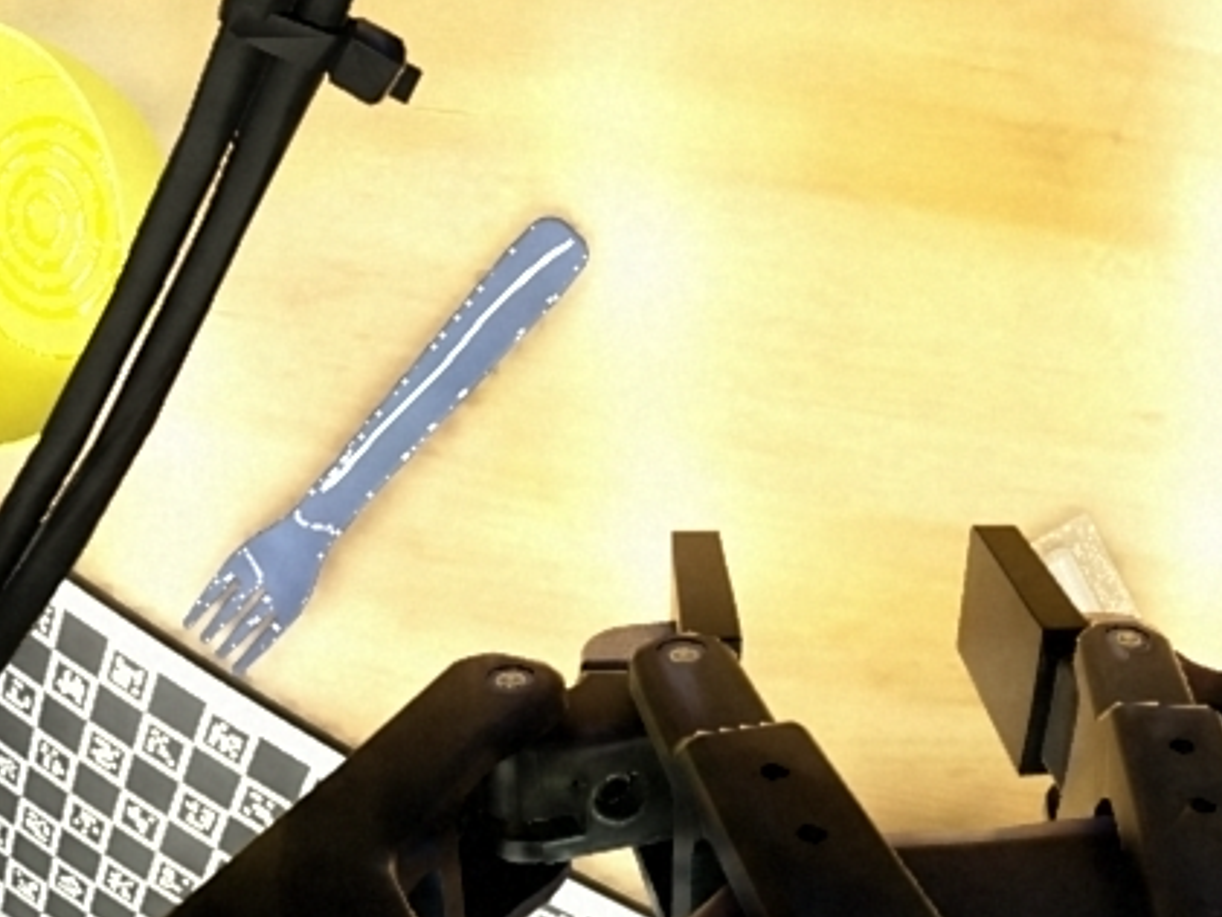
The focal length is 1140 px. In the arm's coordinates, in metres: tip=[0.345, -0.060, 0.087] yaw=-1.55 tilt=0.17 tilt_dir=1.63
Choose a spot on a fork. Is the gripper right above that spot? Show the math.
Fork: at (410, 413)
Going straight down, the gripper lands at: (839, 386)
Error right in the picture ~ -0.112 m
Error up in the picture ~ -0.013 m
Picture right, in the arm's axes = (cos(yaw), sin(yaw)) = (cos(-1.55), sin(-1.55)) = (0.021, -1.000)
Picture up, in the arm's axes = (-sin(yaw), cos(yaw)) = (1.000, 0.021)
Move = error right * picture right + error up * picture up = -0.112 * (0.021, -1.000) + (-0.013) * (1.000, 0.021) = (-0.015, 0.112) m
Target = tip + move = (0.345, -0.060) + (-0.015, 0.112) = (0.330, 0.052) m
Distance to move = sqrt((-0.015)**2 + 0.112**2) = 0.113 m
Lined up (within 0.02 m)? 0.113 >= 0.02, so no
